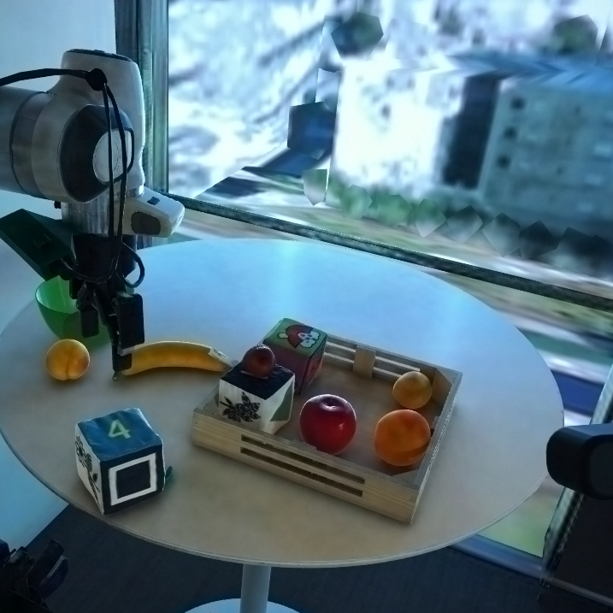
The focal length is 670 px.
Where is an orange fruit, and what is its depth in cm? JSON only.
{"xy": [413, 439], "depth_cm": 83.4}
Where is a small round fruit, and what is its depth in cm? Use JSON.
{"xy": [414, 388], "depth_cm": 97.0}
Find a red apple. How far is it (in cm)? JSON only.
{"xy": [338, 422], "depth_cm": 84.1}
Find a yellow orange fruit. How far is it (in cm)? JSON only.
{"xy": [67, 355], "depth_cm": 96.5}
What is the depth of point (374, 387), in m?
1.03
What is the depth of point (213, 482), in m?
0.83
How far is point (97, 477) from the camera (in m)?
0.75
